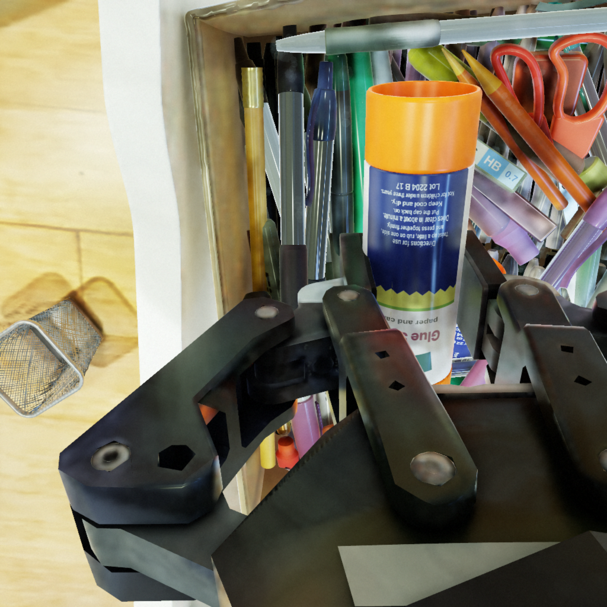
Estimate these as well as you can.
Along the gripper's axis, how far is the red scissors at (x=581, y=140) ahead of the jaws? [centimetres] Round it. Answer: 7 cm
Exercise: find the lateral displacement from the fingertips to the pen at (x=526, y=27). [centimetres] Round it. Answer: Right 4 cm
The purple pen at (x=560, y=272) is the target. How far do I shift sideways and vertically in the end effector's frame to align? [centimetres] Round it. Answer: Right 7 cm, then down 3 cm
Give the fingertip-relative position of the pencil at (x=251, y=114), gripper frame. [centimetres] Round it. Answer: Left 5 cm, then up 3 cm, then forward 7 cm
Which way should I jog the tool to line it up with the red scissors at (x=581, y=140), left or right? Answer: Right
